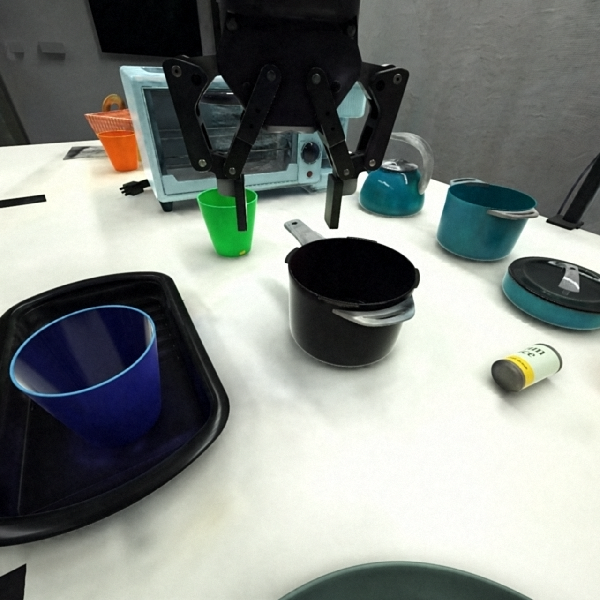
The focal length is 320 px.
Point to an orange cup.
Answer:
[125,149]

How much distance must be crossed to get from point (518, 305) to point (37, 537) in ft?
1.47

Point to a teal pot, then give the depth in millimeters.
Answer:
[490, 227], 422 millimeters

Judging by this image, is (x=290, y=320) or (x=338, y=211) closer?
(x=338, y=211)

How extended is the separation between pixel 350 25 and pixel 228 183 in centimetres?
11.2

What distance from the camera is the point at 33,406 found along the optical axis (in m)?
0.25

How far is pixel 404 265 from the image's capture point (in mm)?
300

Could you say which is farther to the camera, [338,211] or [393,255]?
[393,255]

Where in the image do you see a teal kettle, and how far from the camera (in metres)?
(400,197), 0.561 metres

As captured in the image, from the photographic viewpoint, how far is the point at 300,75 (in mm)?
183

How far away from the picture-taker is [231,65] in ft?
0.58

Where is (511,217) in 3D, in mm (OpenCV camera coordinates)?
(260, -101, 391)

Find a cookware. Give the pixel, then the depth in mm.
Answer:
(540, 276), 377 mm

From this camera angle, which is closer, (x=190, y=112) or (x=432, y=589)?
(x=432, y=589)

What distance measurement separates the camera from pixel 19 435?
0.747 ft

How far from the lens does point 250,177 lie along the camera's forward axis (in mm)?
580

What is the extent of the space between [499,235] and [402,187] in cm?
19.2

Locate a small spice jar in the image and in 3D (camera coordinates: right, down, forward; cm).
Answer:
[523,371], at (18.3, 5.9, 26.2)

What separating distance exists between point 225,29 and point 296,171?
1.510 feet

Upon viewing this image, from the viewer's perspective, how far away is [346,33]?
0.17 meters

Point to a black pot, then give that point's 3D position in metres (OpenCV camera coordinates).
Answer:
[327,308], at (0.021, 0.007, 0.249)

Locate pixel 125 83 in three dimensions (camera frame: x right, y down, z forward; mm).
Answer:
(-275, -341, 504)

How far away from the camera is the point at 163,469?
18.8 cm
